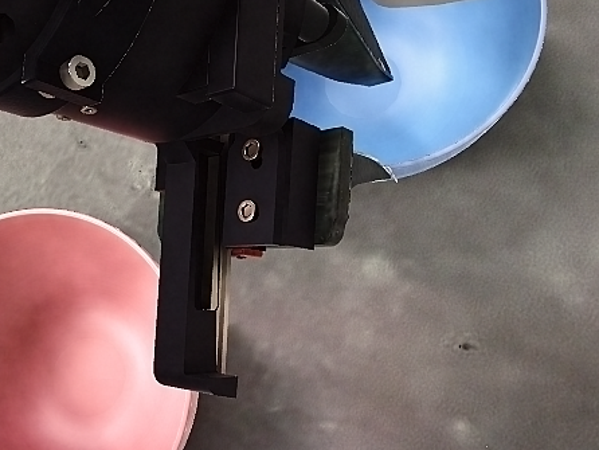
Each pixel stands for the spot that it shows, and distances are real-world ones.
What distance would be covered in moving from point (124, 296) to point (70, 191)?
0.252ft

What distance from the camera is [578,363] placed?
0.994 ft

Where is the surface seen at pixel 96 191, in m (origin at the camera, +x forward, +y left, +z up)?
(0.342, 0.117, 0.019)

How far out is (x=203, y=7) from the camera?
112 mm

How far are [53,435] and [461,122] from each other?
0.843 feet

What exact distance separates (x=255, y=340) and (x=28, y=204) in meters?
0.155

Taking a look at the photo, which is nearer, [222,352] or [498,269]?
[222,352]

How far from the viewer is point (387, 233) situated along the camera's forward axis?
32.4 cm

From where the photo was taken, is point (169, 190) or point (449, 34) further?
point (449, 34)

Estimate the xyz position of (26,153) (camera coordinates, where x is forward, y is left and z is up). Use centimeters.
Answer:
(35.1, 16.2, 4.2)

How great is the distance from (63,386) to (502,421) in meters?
0.219

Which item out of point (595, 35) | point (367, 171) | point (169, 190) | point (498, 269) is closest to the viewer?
point (169, 190)

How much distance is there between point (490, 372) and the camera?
304 mm

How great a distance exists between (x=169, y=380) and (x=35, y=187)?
251mm

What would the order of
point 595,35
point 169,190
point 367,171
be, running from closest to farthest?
1. point 169,190
2. point 367,171
3. point 595,35

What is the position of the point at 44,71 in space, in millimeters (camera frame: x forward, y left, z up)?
(96, 41, 25)

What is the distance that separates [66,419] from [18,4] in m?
0.268

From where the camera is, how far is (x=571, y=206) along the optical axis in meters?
0.321

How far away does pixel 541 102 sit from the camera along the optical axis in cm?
33.4

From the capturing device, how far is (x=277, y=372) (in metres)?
0.311

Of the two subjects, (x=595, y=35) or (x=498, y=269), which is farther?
(x=595, y=35)

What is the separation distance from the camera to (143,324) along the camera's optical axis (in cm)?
31.1

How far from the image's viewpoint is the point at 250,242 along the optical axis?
0.446ft
